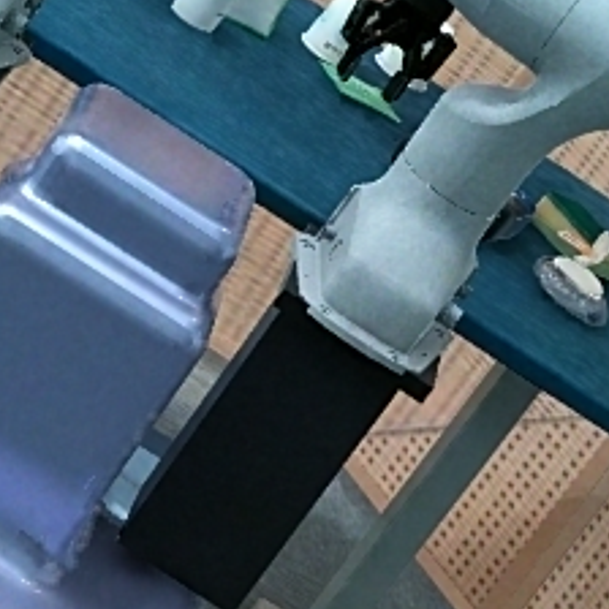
Need depth of the white handled scrub brush near (x=585, y=305) from the camera.
Answer:
3.11 m.
Pixel (x=275, y=346) — depth?
Answer:
2.73 m.
Pixel (x=227, y=515): more than 1 m from the lens or not?
Answer:
Yes.
